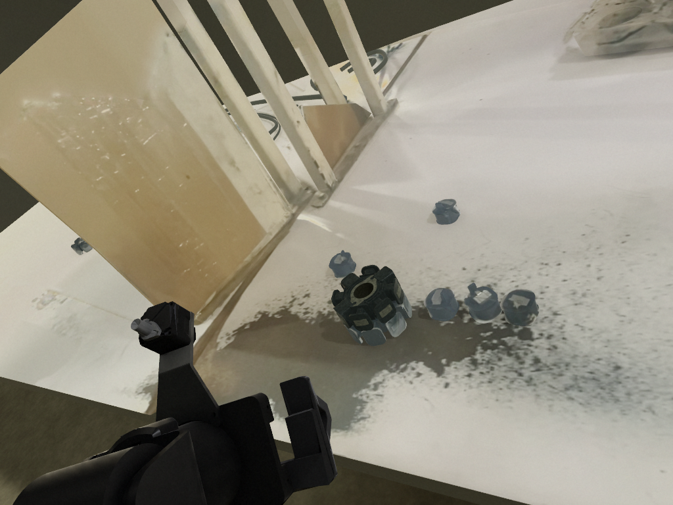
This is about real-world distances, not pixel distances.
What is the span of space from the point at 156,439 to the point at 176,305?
0.089 meters

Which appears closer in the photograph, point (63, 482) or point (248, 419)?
point (63, 482)

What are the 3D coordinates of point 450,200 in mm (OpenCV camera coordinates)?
(154, -71, 663)

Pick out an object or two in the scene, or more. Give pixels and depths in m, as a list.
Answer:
- dark grey rotor (349, 306): 0.538 m
- dark blue block (520, 308): 0.472 m

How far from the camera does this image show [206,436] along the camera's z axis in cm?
28.9

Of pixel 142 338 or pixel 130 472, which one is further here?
pixel 142 338

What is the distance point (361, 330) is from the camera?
536mm

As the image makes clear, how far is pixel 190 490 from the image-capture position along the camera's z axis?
0.783 feet

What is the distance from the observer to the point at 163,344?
1.037 ft

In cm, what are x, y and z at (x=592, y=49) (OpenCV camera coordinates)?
(43.0, -34.0, 82.3)

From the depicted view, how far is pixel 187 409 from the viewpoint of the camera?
0.310 meters

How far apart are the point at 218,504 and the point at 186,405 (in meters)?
0.063

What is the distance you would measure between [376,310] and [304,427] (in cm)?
22.2

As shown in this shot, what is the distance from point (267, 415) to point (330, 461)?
5.0 cm

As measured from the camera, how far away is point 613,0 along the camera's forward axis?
33.77 inches

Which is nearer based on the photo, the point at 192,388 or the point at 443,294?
the point at 192,388

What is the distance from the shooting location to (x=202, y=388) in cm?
30.8

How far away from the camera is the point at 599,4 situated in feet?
2.860
